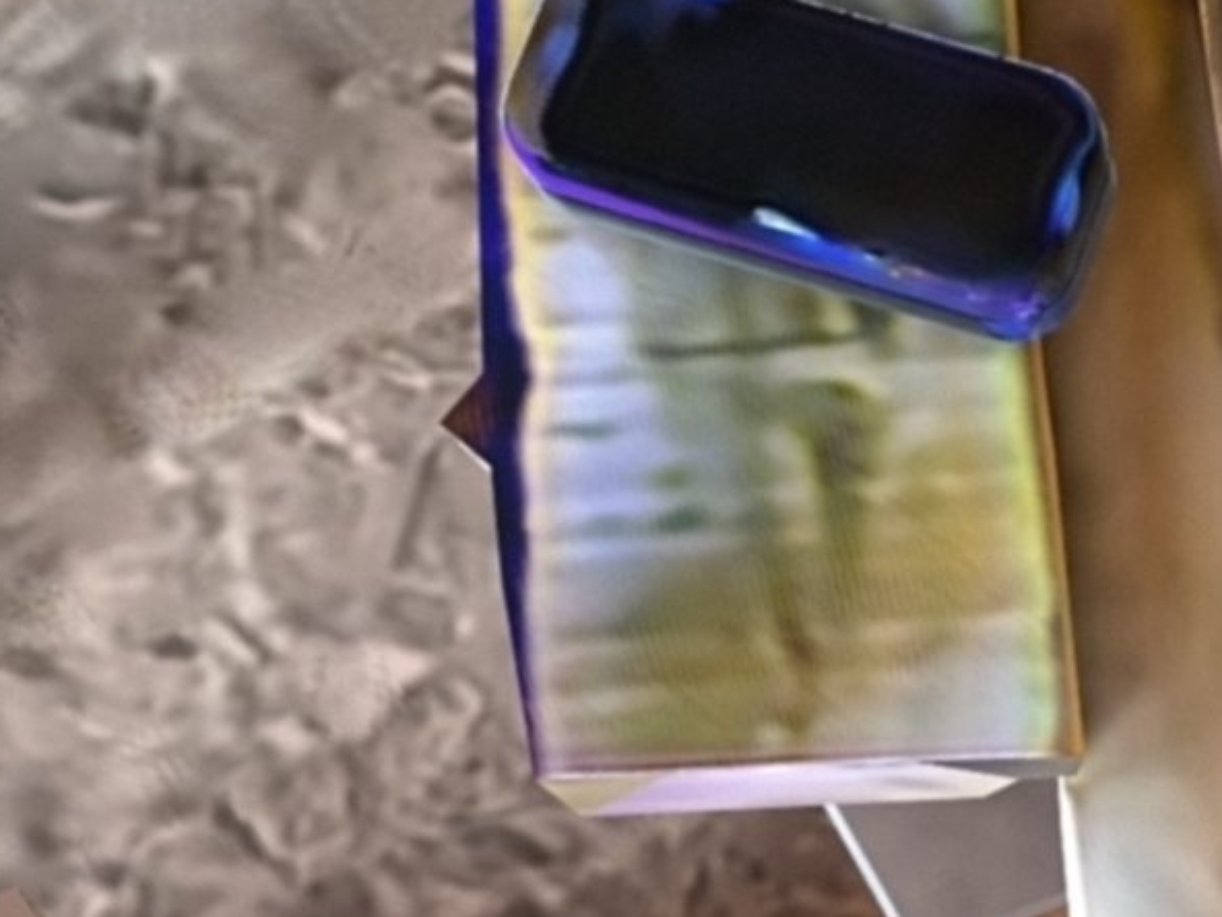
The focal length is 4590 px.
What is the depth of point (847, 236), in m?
0.929
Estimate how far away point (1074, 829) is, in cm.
94.3
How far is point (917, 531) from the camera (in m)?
0.935
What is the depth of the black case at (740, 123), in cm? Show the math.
Real size: about 12.5 cm
Opposite edges: (518, 58), (1104, 229)
Apparent size = sqrt((1104 - 518)^2 + (229 - 58)^2) = 610 px
Depth = focal length * real size / apparent size = 4590 * 12.5 / 610 = 94.1 cm
